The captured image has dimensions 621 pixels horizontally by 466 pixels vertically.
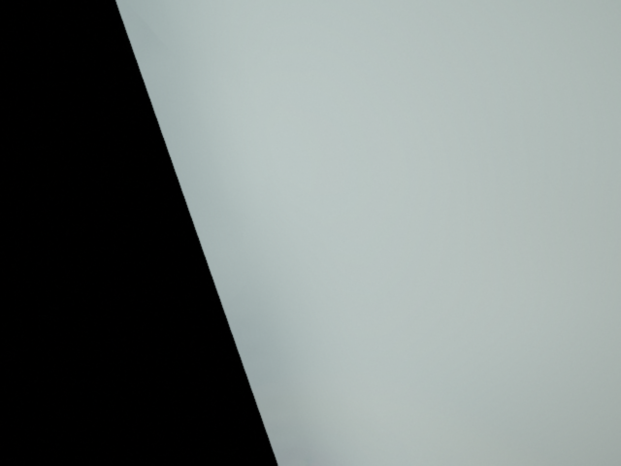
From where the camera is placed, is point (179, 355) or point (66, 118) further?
point (179, 355)

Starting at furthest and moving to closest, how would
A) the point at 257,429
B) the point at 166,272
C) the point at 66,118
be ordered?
the point at 257,429 → the point at 166,272 → the point at 66,118

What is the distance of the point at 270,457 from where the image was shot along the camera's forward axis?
2100 mm

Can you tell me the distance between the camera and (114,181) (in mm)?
1837

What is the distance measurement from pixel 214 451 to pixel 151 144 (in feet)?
1.742

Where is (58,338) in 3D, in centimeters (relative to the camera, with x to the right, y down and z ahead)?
(-35.5, 14.8, 198.6)

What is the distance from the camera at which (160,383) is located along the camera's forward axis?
2.027 metres

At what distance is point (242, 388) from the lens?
6.650 ft

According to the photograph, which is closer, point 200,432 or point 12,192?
point 12,192

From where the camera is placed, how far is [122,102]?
1.772m

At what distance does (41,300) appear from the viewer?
1.950m

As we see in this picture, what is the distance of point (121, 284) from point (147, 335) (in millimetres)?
92

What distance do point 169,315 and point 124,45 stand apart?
415 mm

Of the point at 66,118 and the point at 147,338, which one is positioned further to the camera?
the point at 147,338

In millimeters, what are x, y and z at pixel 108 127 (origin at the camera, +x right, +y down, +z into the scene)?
(-257, -134, 1793)

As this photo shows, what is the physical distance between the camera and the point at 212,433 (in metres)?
2.076

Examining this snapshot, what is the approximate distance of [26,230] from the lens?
1885 mm

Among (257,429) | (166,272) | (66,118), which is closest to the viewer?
(66,118)

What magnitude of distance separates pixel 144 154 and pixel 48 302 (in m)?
0.282

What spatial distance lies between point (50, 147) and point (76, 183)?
62 mm

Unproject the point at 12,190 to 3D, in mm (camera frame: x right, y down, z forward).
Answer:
(-392, -55, 1851)

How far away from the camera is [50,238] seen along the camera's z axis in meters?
1.891

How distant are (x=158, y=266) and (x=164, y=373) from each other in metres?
0.187
